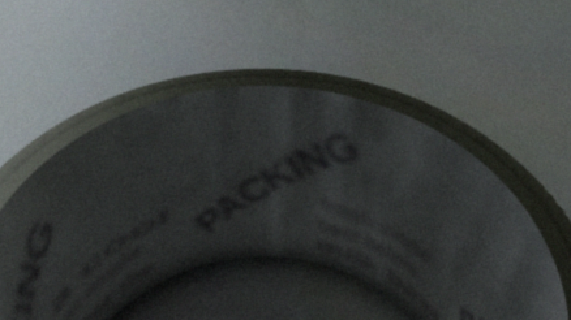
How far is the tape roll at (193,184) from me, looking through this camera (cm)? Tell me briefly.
The tape roll at (193,184) lies at roughly 12.6 centimetres from the camera.
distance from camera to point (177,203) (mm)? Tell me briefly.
The range from the camera to point (177,203) is 127 millimetres.
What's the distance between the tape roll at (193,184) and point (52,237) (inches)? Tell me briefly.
Between the tape roll at (193,184) and point (52,237), the distance is 1.2 inches.
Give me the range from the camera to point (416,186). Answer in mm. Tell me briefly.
Point (416,186) lies at roughly 116 millimetres from the camera.
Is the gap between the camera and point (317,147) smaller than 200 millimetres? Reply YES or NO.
YES
